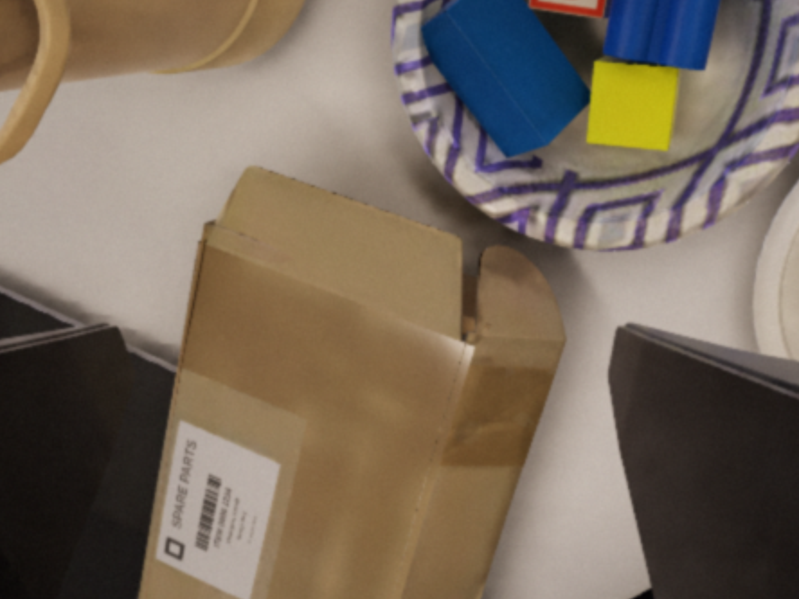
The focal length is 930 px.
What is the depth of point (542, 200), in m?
0.347
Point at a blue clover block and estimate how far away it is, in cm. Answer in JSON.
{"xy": [661, 27], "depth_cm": 31.4}
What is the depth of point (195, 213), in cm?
42.6
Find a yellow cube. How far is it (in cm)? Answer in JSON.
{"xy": [636, 94], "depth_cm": 32.5}
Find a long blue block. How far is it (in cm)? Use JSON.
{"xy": [513, 72], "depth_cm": 32.5}
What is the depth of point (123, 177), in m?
0.431
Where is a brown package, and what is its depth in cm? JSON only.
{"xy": [393, 481], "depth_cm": 37.8}
